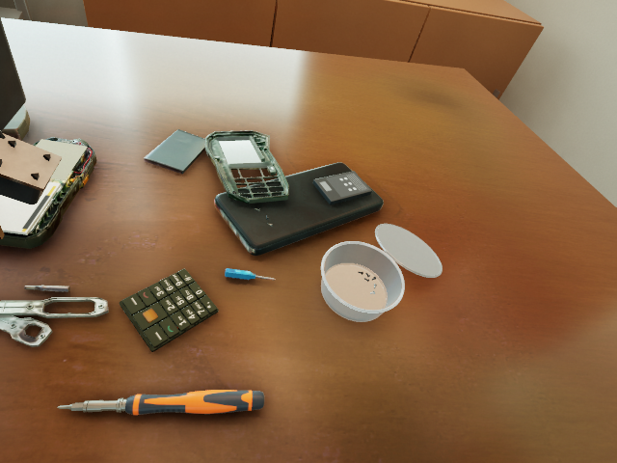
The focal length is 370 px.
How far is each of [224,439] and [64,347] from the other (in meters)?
0.121

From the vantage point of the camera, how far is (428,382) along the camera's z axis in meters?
0.282

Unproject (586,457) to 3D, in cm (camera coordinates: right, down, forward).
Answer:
(20.0, 16.3, 26.9)

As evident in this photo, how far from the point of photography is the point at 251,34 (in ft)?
3.402

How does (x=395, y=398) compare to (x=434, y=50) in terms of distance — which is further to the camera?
(x=434, y=50)

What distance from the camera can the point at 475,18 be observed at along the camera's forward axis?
1179 mm

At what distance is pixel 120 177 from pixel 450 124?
1.563ft

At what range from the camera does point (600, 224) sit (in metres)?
0.483

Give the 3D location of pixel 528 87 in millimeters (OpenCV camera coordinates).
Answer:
(921, -602, 1561)

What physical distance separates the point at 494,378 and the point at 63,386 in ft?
1.005

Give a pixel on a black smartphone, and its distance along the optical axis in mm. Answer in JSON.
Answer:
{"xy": [287, 230], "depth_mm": 338}

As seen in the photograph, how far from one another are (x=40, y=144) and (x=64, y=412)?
0.242m

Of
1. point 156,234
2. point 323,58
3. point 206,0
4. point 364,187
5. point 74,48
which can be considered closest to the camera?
point 156,234

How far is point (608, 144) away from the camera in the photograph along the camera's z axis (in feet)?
4.223

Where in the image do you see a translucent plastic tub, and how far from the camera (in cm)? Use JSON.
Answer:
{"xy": [344, 297], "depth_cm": 31.4}

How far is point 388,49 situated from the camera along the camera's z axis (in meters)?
1.179

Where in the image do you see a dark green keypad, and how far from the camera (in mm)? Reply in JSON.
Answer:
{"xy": [179, 292], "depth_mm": 286}

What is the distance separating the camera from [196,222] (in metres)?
0.340

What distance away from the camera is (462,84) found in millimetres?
711

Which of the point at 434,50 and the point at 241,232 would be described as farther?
the point at 434,50
